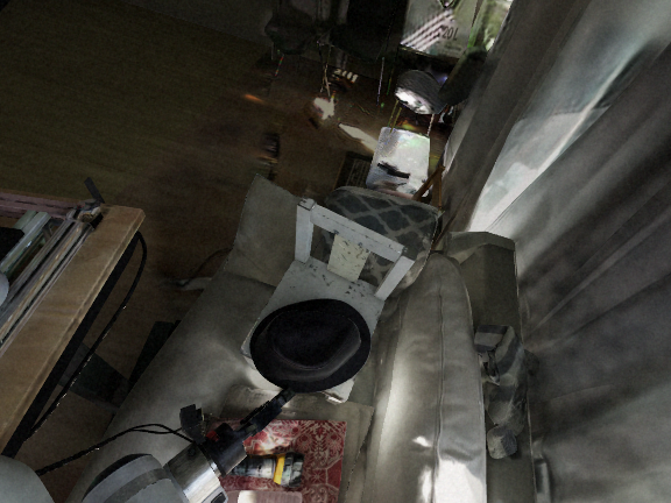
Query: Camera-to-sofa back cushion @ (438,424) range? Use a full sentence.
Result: Along the camera's viewing axis, the sofa back cushion @ (438,424) is 24.8 in out.
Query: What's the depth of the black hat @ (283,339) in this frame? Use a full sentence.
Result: Looking through the camera, the black hat @ (283,339) is about 26.7 in away.
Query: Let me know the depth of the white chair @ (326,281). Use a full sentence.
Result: In this image, the depth of the white chair @ (326,281) is roughly 33.4 in.
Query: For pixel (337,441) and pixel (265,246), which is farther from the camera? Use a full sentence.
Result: In this photo, of pixel (337,441) and pixel (265,246), the more distant one is pixel (265,246).
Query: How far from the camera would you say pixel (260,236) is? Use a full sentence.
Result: Seen from the camera, pixel (260,236) lies at a depth of 43.3 in.
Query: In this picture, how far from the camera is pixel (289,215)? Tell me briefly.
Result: In camera coordinates, pixel (289,215) has a depth of 42.5 in.
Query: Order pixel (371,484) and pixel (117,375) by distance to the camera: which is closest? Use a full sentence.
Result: Out of pixel (371,484) and pixel (117,375), closest to the camera is pixel (371,484).
